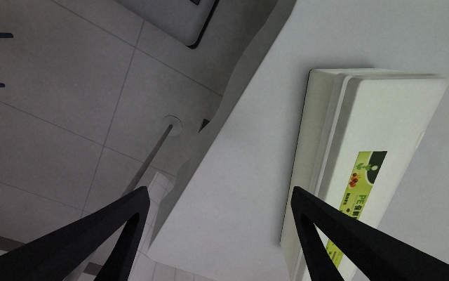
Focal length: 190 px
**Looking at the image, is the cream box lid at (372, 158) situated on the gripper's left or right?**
right

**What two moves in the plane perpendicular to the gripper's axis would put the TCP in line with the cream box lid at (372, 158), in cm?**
right by 15.2 cm, down by 2.2 cm

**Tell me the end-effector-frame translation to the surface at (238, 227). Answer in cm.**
right by 2.9 cm, down by 23.7 cm, forward by 16.4 cm

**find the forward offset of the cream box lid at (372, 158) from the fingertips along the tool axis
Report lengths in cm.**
about 7.5 cm

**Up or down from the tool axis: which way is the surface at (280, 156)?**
down

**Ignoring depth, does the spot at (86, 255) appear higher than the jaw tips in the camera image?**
no

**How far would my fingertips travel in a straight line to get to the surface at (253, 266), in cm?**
about 40.3 cm

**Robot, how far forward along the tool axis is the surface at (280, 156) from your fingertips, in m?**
about 0.165 m

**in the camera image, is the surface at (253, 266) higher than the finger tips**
no

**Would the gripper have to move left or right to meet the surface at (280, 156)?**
right

